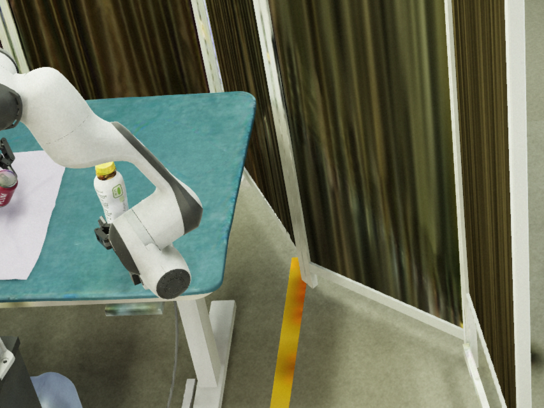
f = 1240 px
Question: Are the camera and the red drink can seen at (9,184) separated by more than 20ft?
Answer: no

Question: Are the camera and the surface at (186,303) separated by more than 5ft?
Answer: yes

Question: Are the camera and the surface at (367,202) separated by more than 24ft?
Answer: no

